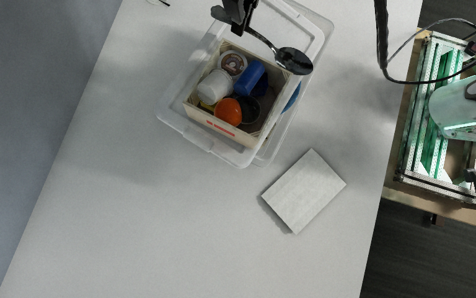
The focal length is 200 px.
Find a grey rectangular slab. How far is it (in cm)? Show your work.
Pixel: (285, 194)
Edges: (278, 215), (329, 166)
Size in pixels = √((329 - 278)² + (215 - 166)²) = 71 px
True size ≈ 16.8 cm
Depth = focal length · true size / size in pixels = 200 · 16.8 / 71 = 47.3 cm
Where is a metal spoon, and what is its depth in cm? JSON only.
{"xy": [285, 58], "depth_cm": 36.3}
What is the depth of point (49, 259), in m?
0.439
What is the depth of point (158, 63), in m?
0.501
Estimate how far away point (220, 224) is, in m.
0.466
